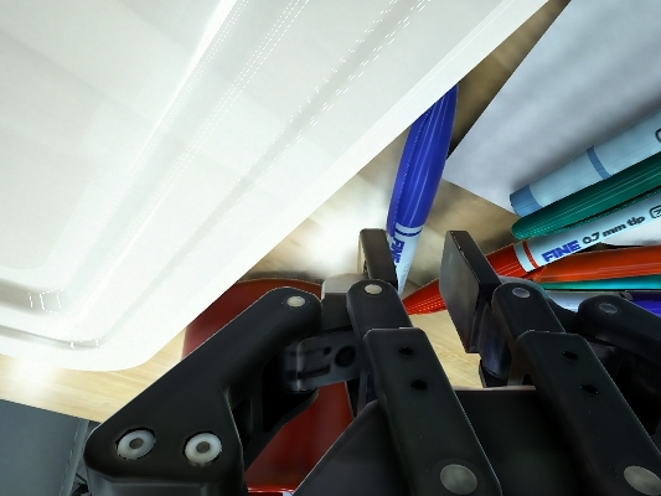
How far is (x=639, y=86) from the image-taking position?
0.137 meters

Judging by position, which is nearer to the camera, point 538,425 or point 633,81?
point 538,425

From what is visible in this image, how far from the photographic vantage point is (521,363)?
0.104 metres

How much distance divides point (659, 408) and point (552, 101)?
80 mm

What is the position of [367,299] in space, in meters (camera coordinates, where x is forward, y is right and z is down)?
(0.118, 0.008, 0.012)

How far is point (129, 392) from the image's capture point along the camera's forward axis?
31.0 cm

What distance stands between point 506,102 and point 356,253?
3.22 inches

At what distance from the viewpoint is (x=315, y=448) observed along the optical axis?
17.2cm

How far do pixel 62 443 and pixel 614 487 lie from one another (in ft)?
6.017

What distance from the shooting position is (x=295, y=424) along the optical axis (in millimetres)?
174

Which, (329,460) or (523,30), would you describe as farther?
(523,30)

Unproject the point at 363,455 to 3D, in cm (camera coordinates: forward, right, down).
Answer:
(8.1, 0.5, 3.2)

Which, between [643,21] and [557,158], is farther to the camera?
[557,158]

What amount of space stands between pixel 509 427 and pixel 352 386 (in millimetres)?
45

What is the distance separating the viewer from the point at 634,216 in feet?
0.539

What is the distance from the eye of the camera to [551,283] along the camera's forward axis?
0.672ft

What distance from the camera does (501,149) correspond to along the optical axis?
6.03 inches
